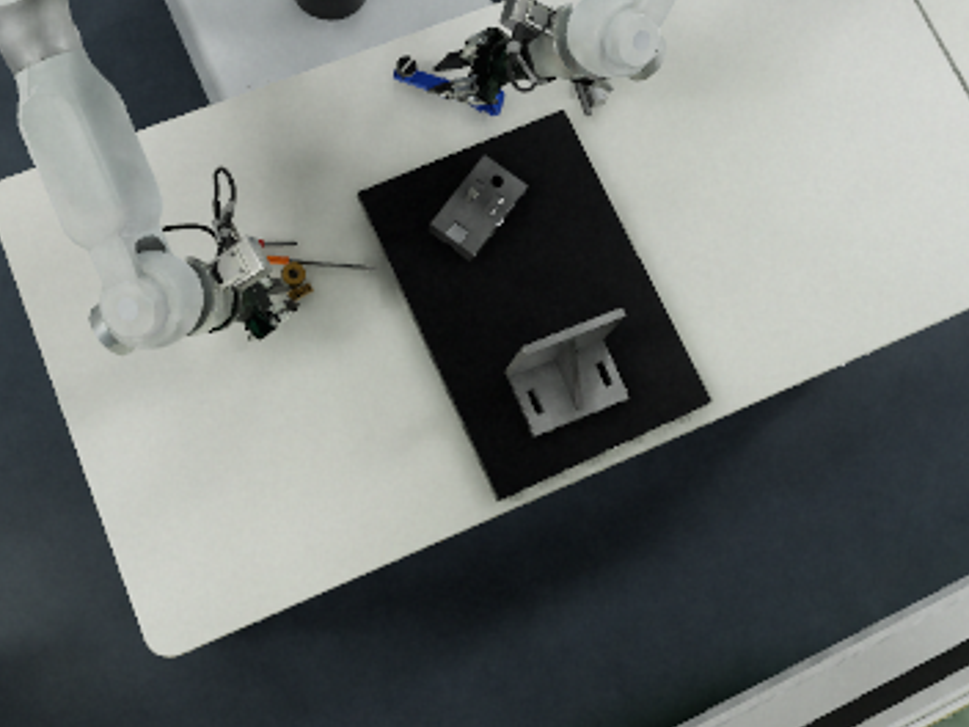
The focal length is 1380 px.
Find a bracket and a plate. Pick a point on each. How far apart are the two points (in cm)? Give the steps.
Bracket: pixel (560, 381), depth ≈ 159.2 cm
Plate: pixel (571, 243), depth ≈ 165.8 cm
Offset across the image ≈ 15.9 cm
Depth offset = 165.8 − 159.2 = 6.6 cm
Distance = √(offset across the image² + depth offset²) = √(15.9² + 6.6²) = 17.2 cm
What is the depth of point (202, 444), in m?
1.568
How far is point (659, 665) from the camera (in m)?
2.243
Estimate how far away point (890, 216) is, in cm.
173.3
